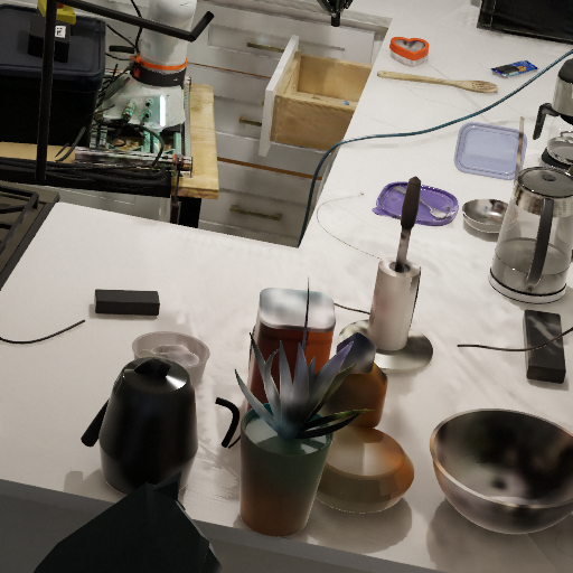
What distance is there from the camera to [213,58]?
5217 millimetres

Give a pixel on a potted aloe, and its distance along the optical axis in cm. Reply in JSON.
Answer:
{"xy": [281, 437], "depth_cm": 302.0}

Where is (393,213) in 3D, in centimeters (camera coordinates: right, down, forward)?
(22.7, -15.6, 406.1)

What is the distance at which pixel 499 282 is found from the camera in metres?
3.838

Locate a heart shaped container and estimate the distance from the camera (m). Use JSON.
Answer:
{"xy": [415, 48], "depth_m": 4.846}

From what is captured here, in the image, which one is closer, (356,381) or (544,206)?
(356,381)

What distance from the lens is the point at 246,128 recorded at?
5305 millimetres

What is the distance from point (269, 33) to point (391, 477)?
227.7 centimetres

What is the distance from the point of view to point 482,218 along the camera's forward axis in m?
4.104

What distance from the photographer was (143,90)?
4.612 metres

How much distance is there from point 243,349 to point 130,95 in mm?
1260

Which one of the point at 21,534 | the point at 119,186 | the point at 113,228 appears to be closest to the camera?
the point at 21,534

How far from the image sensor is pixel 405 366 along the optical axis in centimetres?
353.6

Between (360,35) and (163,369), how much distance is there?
223.4cm

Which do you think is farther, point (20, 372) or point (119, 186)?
point (119, 186)

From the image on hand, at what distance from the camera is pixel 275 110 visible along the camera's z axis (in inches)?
187.67

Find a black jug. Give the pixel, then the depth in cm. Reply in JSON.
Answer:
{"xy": [161, 392], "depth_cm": 302.6}

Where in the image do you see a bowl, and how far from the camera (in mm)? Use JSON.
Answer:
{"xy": [472, 449], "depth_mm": 3268}

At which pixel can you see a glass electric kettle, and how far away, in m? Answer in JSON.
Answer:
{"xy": [529, 236], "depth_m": 3.756}

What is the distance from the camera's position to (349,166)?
13.946 feet

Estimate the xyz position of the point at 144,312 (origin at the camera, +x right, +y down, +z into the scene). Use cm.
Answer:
(-26.6, 4.9, 359.1)

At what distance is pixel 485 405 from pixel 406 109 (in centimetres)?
125.3

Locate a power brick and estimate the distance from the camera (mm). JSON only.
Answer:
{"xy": [124, 306], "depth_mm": 3578}
